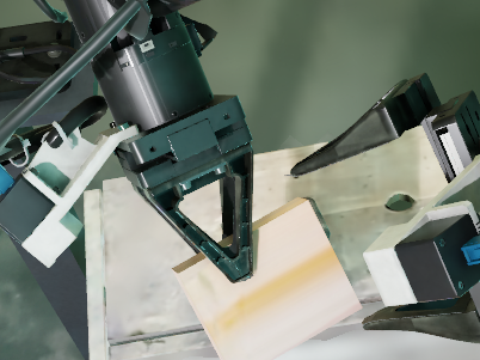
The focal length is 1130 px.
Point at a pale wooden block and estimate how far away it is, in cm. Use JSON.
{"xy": [258, 311], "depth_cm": 65.0}
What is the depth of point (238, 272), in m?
0.642
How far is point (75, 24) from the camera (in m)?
0.618
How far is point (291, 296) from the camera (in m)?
0.652
